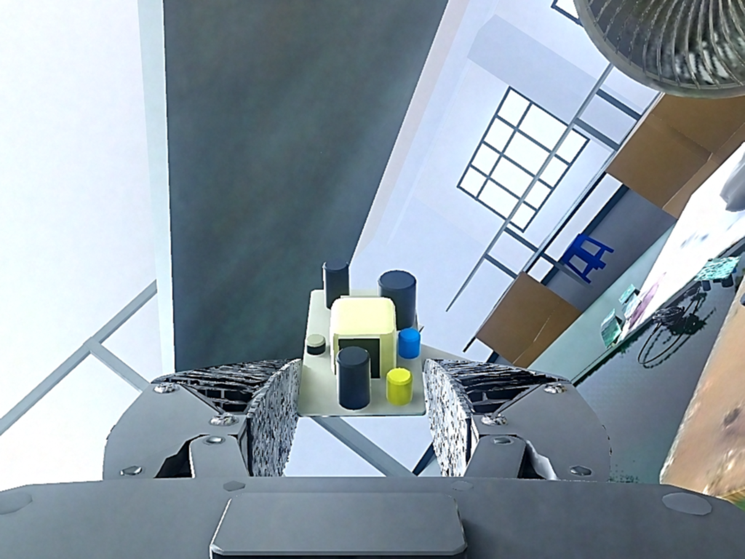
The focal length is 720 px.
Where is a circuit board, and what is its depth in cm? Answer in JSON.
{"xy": [369, 334], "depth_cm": 19.1}
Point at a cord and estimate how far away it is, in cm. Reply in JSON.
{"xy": [676, 312], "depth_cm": 85.0}
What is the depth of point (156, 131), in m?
0.504
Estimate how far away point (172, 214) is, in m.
0.584
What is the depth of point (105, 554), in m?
0.062
